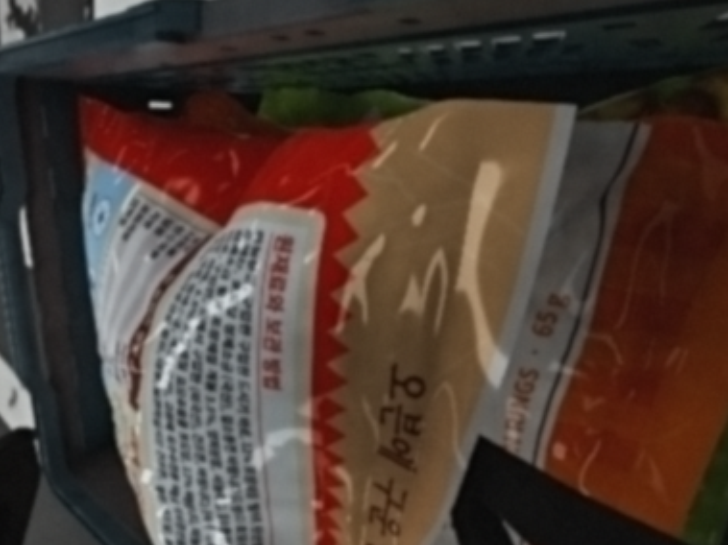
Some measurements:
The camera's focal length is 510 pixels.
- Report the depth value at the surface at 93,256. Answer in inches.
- I'd say 6 in.
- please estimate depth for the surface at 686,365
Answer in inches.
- Roughly 6 in from the viewpoint.
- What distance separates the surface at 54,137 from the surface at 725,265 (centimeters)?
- 23 cm or so.
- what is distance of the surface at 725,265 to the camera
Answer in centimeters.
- Approximately 13 cm.
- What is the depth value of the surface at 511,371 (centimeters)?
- Depth: 16 cm.
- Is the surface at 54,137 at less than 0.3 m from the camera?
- yes
